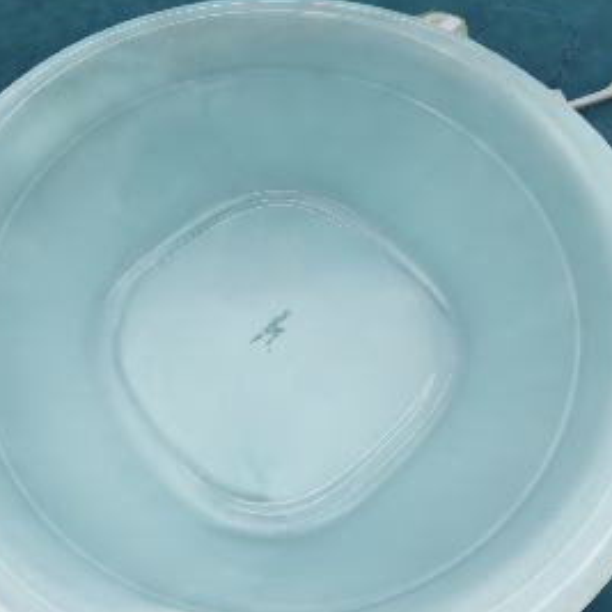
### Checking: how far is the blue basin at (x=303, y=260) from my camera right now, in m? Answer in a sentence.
I'd estimate 0.256 meters.

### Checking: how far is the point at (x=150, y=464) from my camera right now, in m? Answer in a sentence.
I'd estimate 0.207 meters.

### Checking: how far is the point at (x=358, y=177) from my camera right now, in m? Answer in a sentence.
I'd estimate 0.258 meters.

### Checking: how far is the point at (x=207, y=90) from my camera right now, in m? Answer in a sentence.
I'd estimate 0.224 meters.

